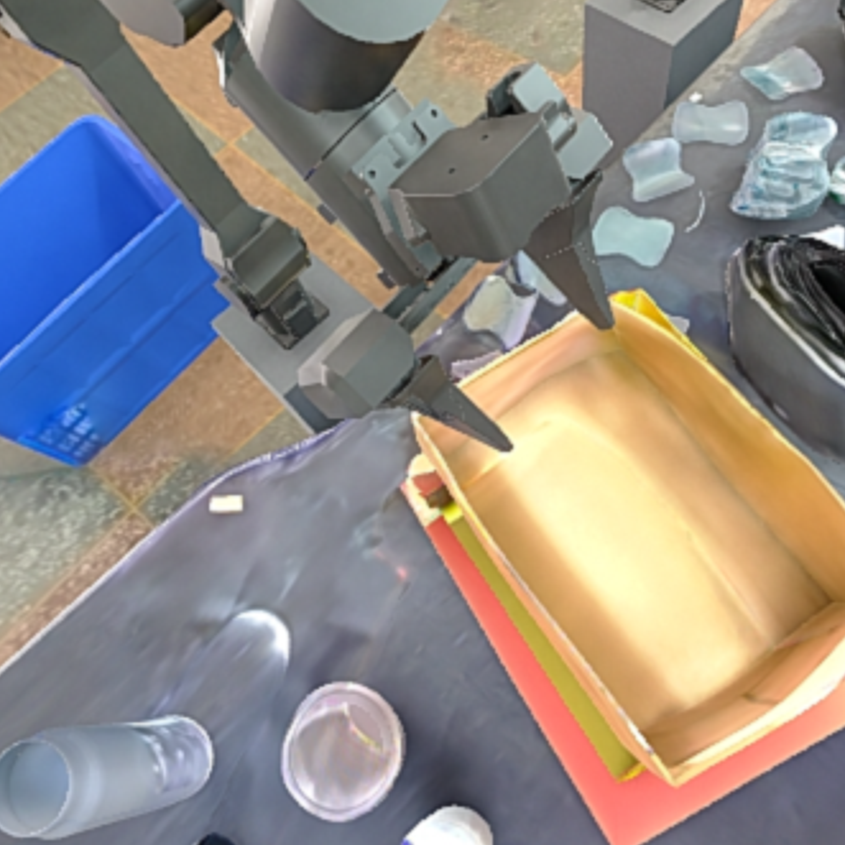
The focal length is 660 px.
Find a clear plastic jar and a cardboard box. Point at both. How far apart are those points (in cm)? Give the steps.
Clear plastic jar: pixel (34, 774), depth ≈ 45.2 cm
Cardboard box: pixel (741, 626), depth ≈ 47.9 cm
Offset in the image plane ≈ 50.9 cm
Depth offset = 47.9 − 45.2 = 2.7 cm
Straight-line distance = √(offset in the image plane² + depth offset²) = √(50.9² + 2.7²) = 51.0 cm
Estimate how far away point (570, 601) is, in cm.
49.8
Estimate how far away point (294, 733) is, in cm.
47.8
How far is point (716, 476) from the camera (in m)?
0.52
